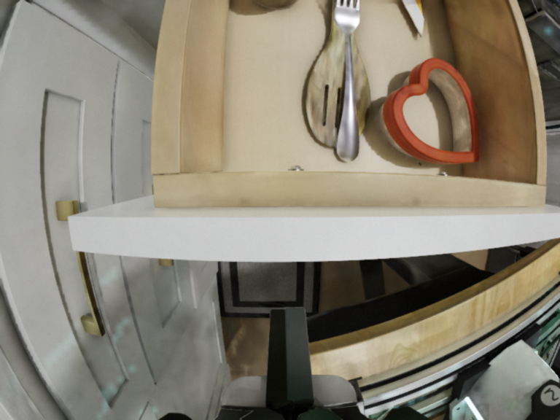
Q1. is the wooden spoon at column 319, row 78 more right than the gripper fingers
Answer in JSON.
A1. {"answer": true}

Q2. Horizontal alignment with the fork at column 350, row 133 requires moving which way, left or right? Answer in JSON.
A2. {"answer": "right"}

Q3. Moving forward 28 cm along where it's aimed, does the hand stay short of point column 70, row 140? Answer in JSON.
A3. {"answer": false}

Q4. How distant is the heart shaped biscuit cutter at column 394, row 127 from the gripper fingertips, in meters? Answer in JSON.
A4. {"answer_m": 0.174}

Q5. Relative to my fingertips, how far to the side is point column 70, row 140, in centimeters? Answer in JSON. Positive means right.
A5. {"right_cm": -22.4}

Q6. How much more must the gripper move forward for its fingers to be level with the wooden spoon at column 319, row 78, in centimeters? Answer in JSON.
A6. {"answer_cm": 17.0}

